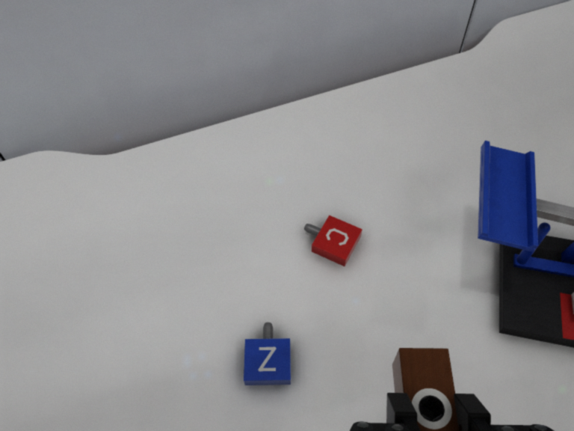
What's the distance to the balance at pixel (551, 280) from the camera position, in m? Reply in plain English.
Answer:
The range from the camera to the balance at pixel (551, 280) is 0.326 m.
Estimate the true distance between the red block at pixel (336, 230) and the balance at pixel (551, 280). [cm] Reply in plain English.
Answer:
A straight line from the red block at pixel (336, 230) to the balance at pixel (551, 280) would be 13.4 cm long.
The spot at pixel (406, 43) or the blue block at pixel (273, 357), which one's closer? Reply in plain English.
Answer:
Of the blue block at pixel (273, 357) and the spot at pixel (406, 43), the one in front from the camera's view is the blue block at pixel (273, 357).
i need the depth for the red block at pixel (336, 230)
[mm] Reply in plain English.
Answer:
The red block at pixel (336, 230) sits 348 mm from the camera.
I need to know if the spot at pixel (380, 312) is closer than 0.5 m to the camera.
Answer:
yes
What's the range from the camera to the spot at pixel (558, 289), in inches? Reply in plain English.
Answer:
Looking through the camera, the spot at pixel (558, 289) is about 12.7 in away.
